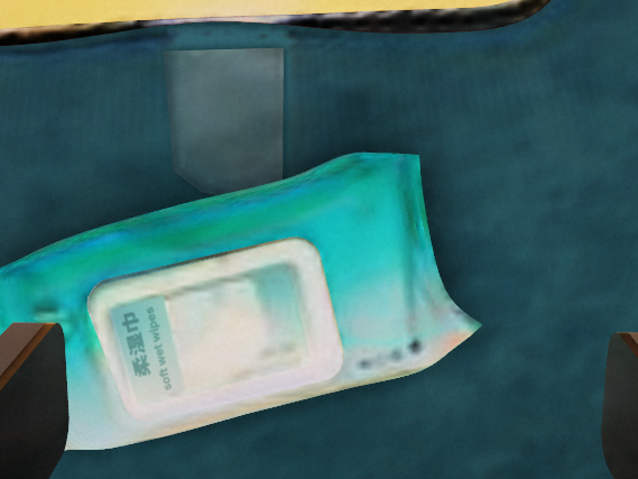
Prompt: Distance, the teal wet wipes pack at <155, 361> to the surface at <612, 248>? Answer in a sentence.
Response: The vector from the teal wet wipes pack at <155, 361> to the surface at <612, 248> has a length of 8.6 inches.

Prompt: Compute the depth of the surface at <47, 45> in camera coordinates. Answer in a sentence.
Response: Relative to the camera, the surface at <47, 45> sits at a depth of 16.1 inches.

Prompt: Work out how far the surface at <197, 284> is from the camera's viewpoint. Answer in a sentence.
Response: From the lens, the surface at <197, 284> is about 15.3 inches away.

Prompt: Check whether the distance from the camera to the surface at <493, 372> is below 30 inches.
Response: yes

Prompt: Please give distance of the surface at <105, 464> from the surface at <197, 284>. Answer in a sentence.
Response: The distance of the surface at <105, 464> from the surface at <197, 284> is about 5.4 inches.

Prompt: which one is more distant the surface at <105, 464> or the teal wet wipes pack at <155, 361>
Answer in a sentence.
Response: Of the surface at <105, 464> and the teal wet wipes pack at <155, 361>, the one with the larger depth is the surface at <105, 464>.

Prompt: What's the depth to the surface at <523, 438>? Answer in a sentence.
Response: The range from the camera to the surface at <523, 438> is 18.2 inches.

